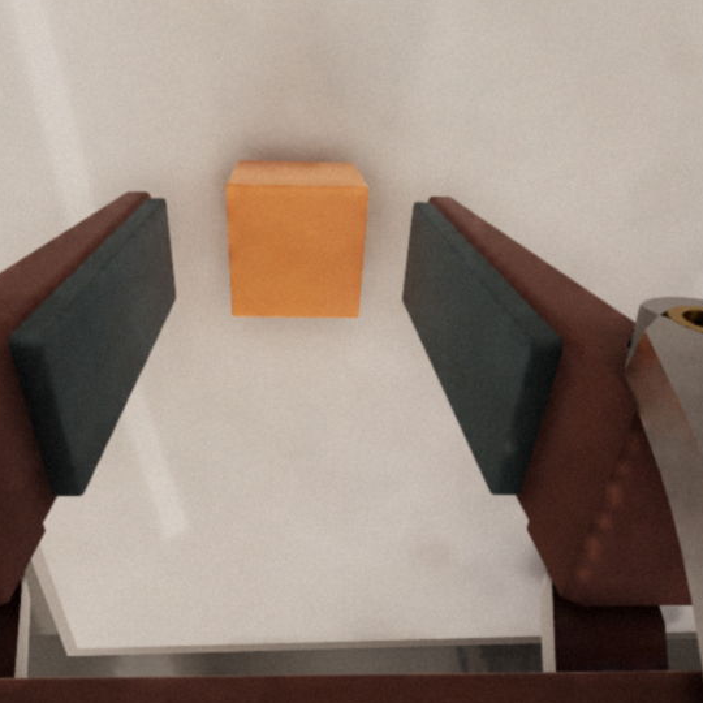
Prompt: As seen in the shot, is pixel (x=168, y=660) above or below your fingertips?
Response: below

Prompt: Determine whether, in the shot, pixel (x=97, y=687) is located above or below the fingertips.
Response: below

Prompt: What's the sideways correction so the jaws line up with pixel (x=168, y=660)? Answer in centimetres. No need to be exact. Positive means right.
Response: -5

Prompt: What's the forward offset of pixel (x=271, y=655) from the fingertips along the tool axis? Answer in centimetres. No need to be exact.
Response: 3

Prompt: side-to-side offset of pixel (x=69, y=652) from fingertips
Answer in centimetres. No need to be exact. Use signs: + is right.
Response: -9

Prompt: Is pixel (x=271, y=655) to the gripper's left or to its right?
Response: left

